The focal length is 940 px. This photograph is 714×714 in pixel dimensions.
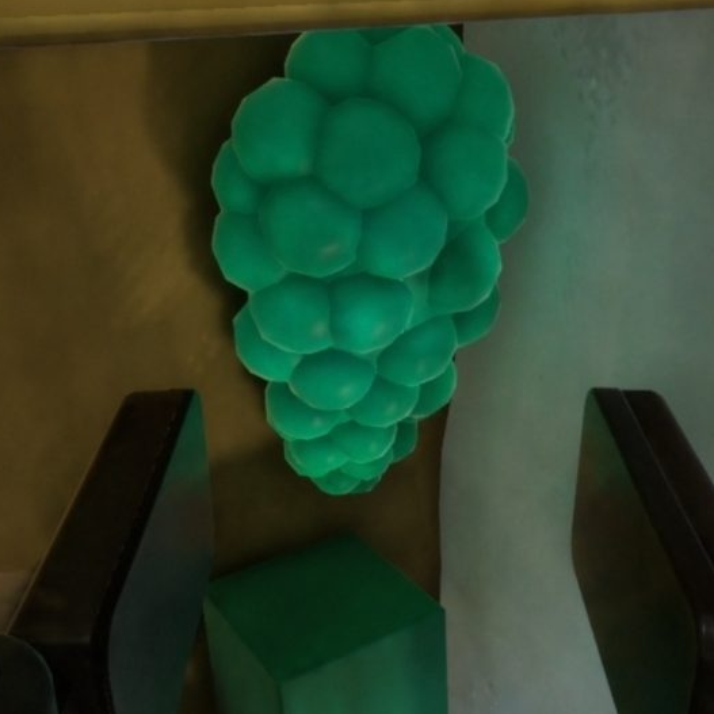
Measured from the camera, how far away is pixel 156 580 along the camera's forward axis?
77 millimetres

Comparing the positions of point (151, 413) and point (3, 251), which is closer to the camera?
point (151, 413)

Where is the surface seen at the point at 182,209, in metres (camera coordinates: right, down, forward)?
(-0.023, -0.020, 0.126)

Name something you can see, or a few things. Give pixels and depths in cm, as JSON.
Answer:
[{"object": "green block", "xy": [336, 680], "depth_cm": 13.8}, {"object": "green toy grapes", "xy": [350, 175], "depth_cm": 10.4}]

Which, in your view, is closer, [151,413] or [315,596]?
[151,413]

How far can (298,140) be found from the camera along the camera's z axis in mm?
104

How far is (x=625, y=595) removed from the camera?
0.080 metres

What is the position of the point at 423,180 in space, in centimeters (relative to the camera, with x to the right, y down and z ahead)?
(0.8, -2.1, 11.0)

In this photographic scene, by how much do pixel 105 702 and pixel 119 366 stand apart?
0.230 feet

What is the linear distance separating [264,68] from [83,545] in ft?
0.251

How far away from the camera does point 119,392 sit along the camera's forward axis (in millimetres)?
130

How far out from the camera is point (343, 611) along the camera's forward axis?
146 millimetres

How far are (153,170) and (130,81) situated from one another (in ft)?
0.037

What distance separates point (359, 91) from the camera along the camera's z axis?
0.106 m

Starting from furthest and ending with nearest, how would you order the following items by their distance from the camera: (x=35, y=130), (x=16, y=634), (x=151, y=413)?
(x=35, y=130)
(x=151, y=413)
(x=16, y=634)

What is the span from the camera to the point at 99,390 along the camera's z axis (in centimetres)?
12.8

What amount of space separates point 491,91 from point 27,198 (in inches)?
2.26

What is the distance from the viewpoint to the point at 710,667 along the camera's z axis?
0.203ft
